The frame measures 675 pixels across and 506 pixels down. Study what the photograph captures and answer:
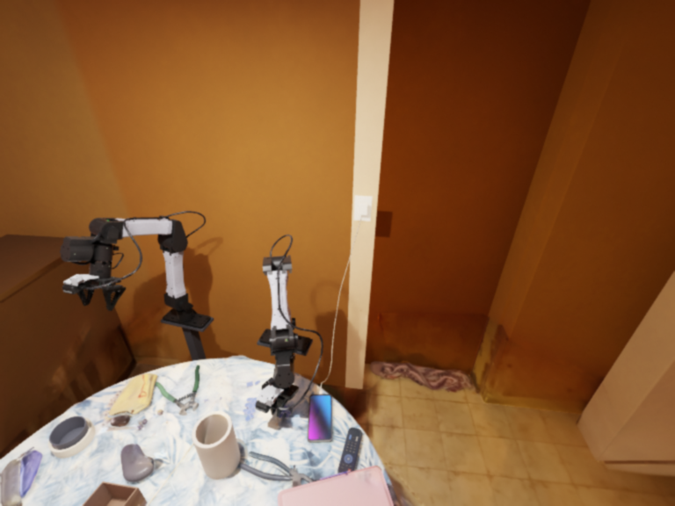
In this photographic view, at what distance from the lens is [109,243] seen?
3.322 feet

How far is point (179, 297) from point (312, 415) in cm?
70.6

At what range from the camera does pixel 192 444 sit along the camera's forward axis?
3.209ft

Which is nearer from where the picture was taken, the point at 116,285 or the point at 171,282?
the point at 116,285

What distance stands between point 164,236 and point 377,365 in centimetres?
151.7

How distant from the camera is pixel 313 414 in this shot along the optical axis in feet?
3.478

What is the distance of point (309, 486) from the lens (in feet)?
2.603

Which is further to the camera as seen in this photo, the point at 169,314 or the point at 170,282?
the point at 169,314

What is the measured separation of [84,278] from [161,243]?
30.3 cm

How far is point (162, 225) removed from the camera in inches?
46.22

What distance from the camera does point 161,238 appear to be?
4.071ft

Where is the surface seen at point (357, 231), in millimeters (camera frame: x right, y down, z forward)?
(86, -93, 1413)

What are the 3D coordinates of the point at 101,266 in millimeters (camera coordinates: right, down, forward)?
(-737, 43, 1018)

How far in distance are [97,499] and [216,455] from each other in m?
0.301

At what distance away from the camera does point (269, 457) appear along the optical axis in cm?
94.0

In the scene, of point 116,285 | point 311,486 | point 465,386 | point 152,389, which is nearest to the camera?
point 311,486

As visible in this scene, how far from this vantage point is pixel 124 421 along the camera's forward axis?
1028mm
